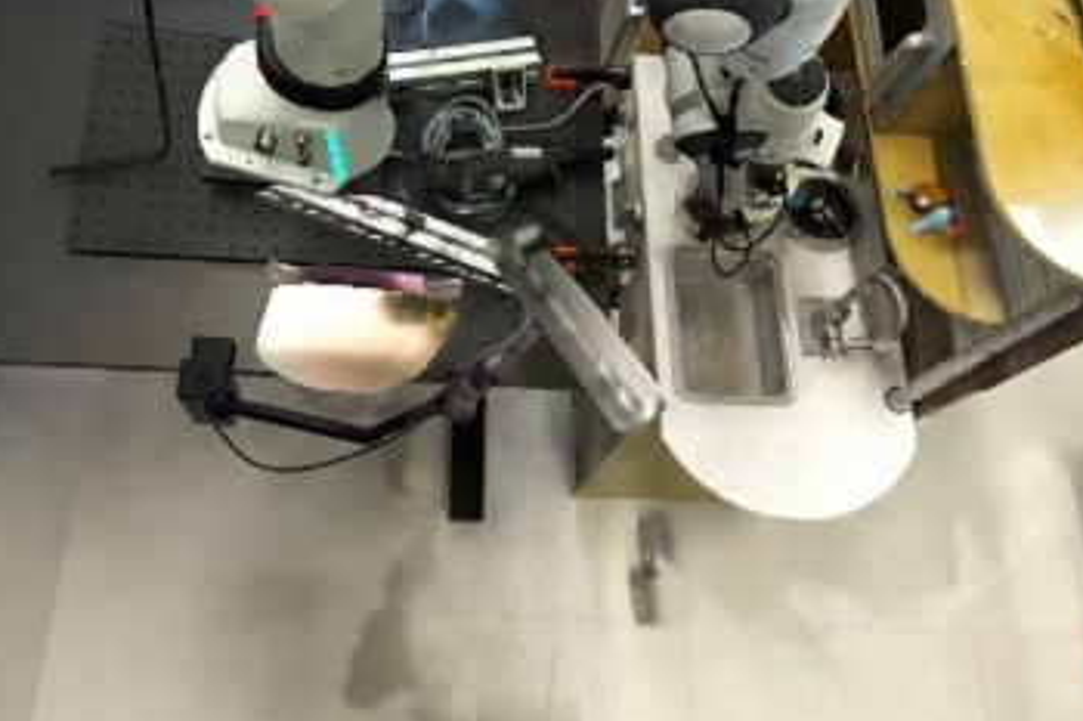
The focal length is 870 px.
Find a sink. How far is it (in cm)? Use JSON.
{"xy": [737, 341], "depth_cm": 135.8}
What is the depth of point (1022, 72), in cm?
94.4
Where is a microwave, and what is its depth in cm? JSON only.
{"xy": [914, 10], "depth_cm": 105.4}
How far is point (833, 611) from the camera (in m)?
1.77
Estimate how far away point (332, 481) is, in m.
1.73
